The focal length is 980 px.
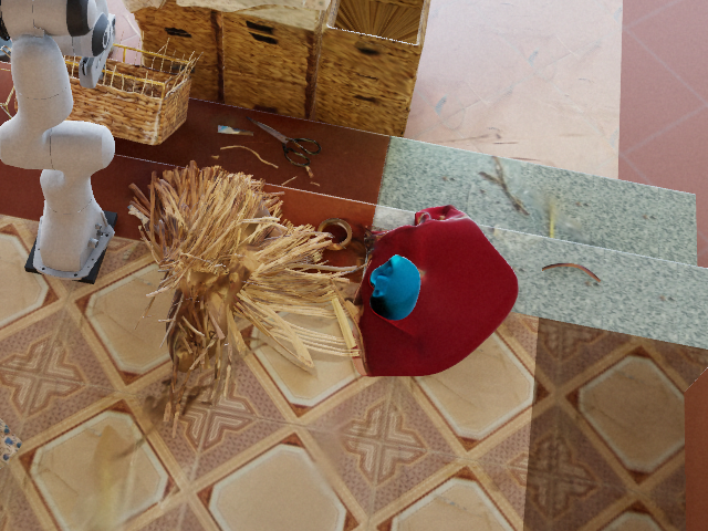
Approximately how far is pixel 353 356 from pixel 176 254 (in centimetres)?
49.0

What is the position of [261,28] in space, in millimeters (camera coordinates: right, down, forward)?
(-260, -668, 2761)

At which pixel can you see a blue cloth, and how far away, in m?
[392, 284], 2.383 m

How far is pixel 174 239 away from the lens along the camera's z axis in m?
2.379

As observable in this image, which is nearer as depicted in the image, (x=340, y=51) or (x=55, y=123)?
(x=55, y=123)

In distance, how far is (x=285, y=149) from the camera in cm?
282.9

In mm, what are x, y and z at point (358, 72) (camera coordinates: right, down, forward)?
(14, -558, 2837)

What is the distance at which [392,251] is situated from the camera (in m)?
2.468

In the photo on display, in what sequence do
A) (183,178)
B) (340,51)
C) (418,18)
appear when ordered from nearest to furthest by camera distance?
(183,178)
(340,51)
(418,18)

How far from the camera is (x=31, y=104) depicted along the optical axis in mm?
2007

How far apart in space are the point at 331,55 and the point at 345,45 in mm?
65

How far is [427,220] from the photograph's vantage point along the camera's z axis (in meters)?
2.495

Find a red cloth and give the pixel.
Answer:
(478, 303)

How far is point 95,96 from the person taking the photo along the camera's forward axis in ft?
8.549

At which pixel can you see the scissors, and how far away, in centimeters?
(267, 128), 286.7 centimeters

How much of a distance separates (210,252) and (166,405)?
1.224ft

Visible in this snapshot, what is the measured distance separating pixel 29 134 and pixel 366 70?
1079 millimetres

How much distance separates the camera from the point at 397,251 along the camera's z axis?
8.075 feet

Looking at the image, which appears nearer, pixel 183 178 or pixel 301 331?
pixel 301 331

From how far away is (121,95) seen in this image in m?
2.595
